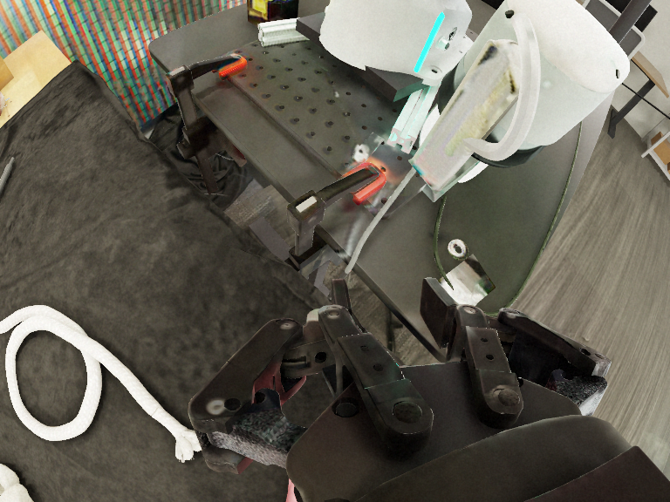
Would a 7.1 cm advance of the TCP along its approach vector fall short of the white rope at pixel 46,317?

No

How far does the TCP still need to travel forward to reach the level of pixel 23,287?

5.5 cm

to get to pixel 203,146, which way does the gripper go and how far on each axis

19.7 cm to the left, 10.5 cm up, 26.6 cm forward

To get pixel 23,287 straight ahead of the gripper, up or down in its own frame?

Down

